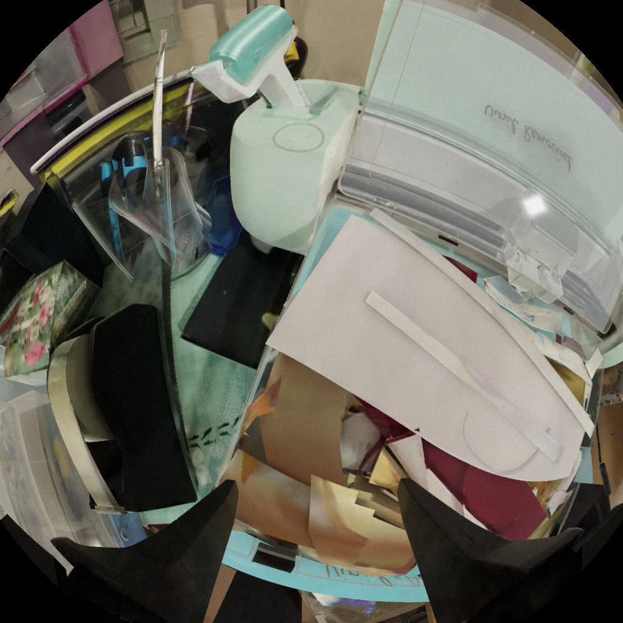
How far should the hand move laterally to line up with the black tape dispenser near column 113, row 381 (inches)? No need to be exact. Answer: 6 to the left
How far do the fingertips need to slide left or right to match up with the long white paper strip near column 499, row 311 (inches)? No need to be exact. Answer: 5 to the right
Which way should the end effector shift to line up with the large white paper sheet near column 411, row 375, left or right? Answer: right
Which direction, left or right, aligns the end effector with the clear container near column 116, row 236? Answer: left
The point at column 272, row 393: lateral and vertical shift needed to align the TCP (inches)? No need to be exact. Answer: 1 to the left; 1 up
Give me the side offset to the point at column 78, row 310, measured from the fingertips. Measure in inches. No need to be exact. Answer: 9 to the left
Up or down in my own frame, to aim at the large white paper sheet near column 411, row 375? Answer: up
